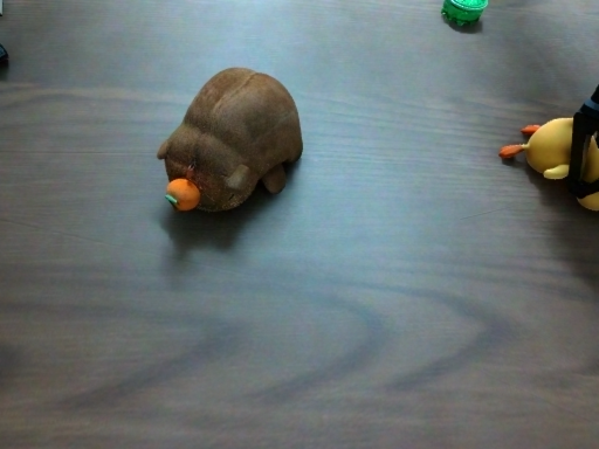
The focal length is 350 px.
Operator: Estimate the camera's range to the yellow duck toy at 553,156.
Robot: roughly 309 millimeters
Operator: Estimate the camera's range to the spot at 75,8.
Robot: roughly 399 millimeters
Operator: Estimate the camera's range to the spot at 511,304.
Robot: roughly 266 millimeters
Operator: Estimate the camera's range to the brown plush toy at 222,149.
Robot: roughly 237 millimeters
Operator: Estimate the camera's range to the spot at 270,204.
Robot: roughly 292 millimeters
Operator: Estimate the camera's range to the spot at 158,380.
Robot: roughly 221 millimeters
